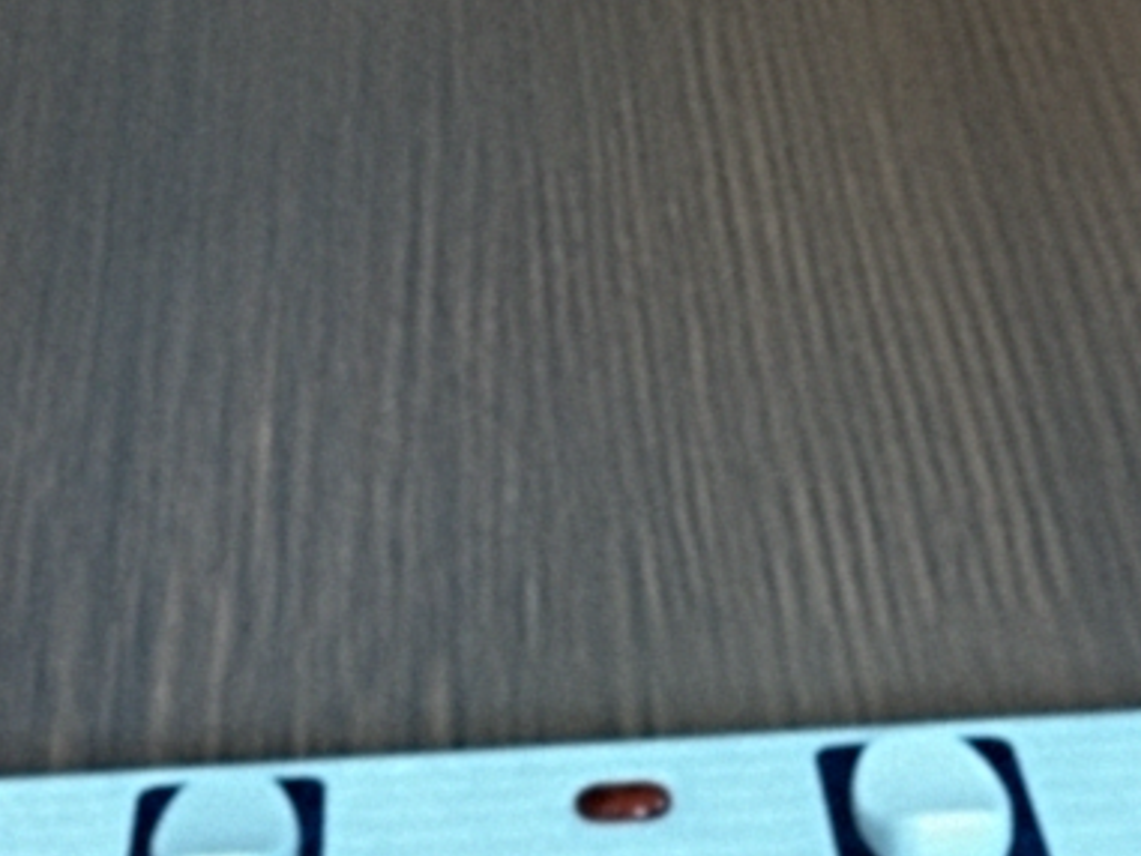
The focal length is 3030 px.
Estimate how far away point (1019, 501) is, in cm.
28.0
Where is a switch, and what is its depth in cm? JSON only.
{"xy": [914, 827], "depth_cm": 22.1}
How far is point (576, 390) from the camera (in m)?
0.297
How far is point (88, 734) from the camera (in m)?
0.274
